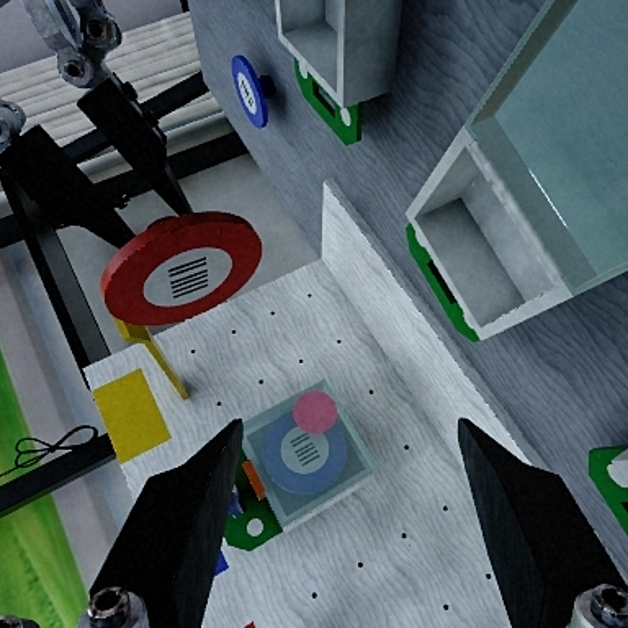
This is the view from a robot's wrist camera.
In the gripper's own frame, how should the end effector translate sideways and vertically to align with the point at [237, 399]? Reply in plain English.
Aligning the claw with the point at [237, 399] in the gripper frame takes 9.0 cm to the left and 14.2 cm down.
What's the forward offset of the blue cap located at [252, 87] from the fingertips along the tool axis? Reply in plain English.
The gripper's remaining advance to be level with the blue cap located at [252, 87] is 33.9 cm.
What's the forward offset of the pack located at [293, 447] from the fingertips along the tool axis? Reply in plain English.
The gripper's remaining advance to be level with the pack located at [293, 447] is 18.9 cm.
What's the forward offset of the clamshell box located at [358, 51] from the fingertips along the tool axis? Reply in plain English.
The gripper's remaining advance to be level with the clamshell box located at [358, 51] is 16.2 cm.
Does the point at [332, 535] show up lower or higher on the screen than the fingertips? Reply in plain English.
The point at [332, 535] is lower in the camera image.
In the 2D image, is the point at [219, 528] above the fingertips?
No.
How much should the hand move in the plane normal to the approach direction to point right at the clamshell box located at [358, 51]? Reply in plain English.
The in-plane displacement from the gripper axis to the clamshell box located at [358, 51] amounts to 0.7 cm to the right and 11.4 cm up.
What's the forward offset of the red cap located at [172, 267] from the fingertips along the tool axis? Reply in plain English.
The gripper's remaining advance to be level with the red cap located at [172, 267] is 5.4 cm.
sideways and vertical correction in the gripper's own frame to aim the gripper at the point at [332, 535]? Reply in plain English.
Aligning the claw with the point at [332, 535] in the tool frame takes 0.8 cm to the left and 21.8 cm down.
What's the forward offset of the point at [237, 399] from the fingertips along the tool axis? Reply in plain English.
The gripper's remaining advance to be level with the point at [237, 399] is 27.4 cm.
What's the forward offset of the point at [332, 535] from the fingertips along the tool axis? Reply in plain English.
The gripper's remaining advance to be level with the point at [332, 535] is 19.8 cm.
